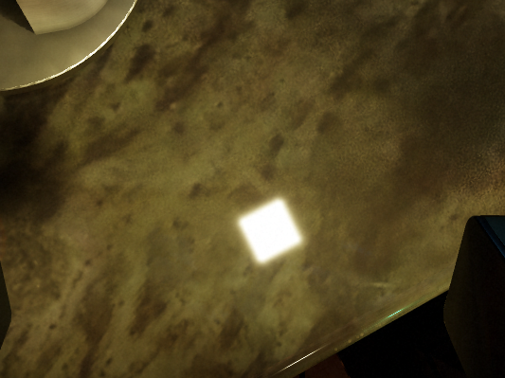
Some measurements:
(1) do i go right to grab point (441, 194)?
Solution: yes
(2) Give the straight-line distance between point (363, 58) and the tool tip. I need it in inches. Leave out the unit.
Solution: 12.3
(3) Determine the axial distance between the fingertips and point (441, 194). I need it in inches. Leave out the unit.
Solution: 9.9
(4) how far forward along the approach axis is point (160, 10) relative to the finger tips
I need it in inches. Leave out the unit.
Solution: 11.1
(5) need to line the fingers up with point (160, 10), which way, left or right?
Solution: left
